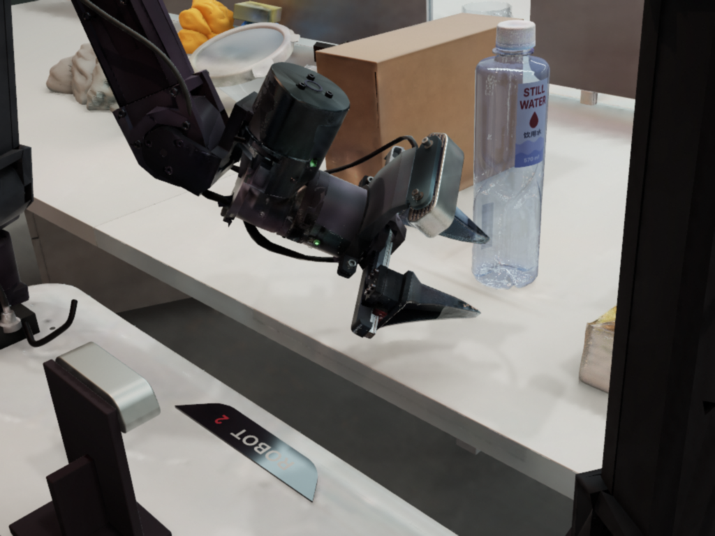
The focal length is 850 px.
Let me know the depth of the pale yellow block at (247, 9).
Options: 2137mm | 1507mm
1507mm
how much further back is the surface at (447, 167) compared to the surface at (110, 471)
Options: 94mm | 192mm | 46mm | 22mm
94mm
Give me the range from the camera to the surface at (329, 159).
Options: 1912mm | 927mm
927mm
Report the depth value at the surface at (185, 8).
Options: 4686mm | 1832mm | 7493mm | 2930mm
1832mm
